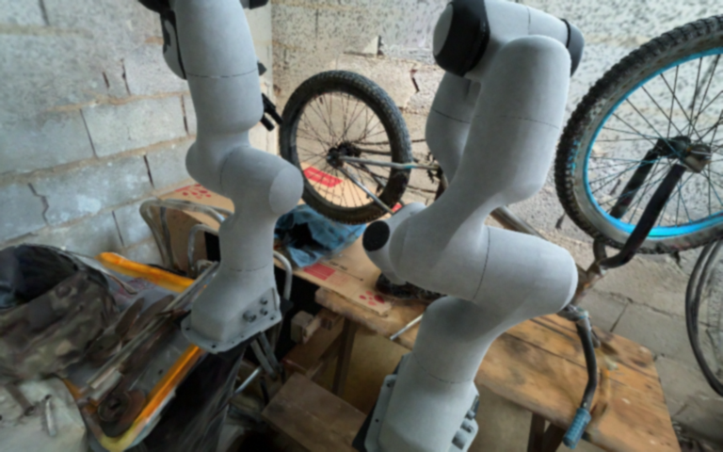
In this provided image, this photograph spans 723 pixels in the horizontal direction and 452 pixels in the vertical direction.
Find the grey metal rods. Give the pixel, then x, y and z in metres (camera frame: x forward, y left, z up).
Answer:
(152,333), at (0.938, 0.572, -0.294)

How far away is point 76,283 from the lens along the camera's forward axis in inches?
35.31

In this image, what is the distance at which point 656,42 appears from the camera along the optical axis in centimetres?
64.4

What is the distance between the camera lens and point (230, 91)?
1.716ft

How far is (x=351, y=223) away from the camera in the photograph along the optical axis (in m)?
1.215

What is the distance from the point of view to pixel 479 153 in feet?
1.427

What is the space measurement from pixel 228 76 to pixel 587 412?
107.7cm

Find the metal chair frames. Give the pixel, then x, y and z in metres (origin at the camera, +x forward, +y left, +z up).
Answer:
(268, 343), at (1.296, 0.350, -0.442)

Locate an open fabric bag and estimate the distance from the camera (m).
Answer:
[45, 320], 0.827 m

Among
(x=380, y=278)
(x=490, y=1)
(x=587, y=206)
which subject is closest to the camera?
(x=490, y=1)

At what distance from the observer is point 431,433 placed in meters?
0.530

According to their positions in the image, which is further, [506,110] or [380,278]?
[380,278]

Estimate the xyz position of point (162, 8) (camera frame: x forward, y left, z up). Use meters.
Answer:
(0.516, 0.299, 0.327)

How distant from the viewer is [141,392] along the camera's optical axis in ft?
2.658

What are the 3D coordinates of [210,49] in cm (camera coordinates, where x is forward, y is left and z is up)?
(48.5, 21.3, 24.9)

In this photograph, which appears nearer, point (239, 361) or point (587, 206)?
point (587, 206)

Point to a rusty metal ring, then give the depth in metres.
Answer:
(129,408), 0.784 metres

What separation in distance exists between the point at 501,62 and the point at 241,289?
24.30 inches

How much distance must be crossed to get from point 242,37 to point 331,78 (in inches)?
22.49

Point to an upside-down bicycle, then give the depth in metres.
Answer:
[663, 241], 0.826 metres

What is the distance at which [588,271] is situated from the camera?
0.916 metres
